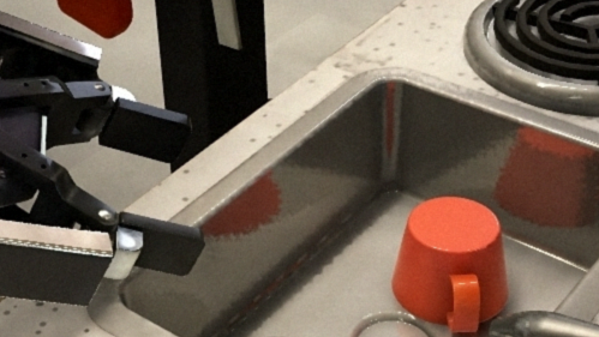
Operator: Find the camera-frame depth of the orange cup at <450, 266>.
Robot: Approx. 0.619 m.
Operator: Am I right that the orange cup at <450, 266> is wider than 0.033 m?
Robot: Yes.
